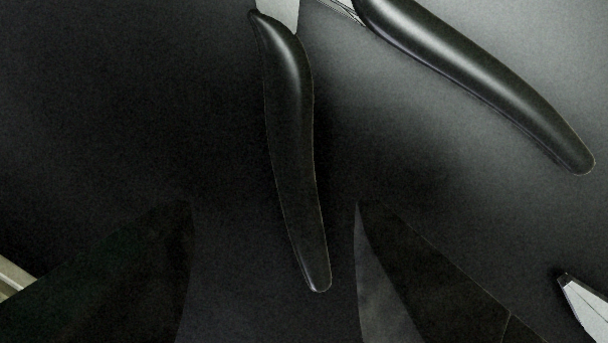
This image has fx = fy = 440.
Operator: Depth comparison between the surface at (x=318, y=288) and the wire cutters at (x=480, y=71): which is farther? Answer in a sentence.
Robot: That would be the surface at (x=318, y=288).
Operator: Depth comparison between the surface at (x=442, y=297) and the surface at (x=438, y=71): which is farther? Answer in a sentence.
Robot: That would be the surface at (x=438, y=71).
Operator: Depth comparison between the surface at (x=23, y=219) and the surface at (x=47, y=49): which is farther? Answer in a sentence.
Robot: That would be the surface at (x=23, y=219).
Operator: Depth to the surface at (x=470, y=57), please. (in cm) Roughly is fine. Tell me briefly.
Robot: About 11 centimeters.
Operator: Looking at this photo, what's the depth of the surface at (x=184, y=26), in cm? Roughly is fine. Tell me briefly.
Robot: About 12 centimeters from the camera.
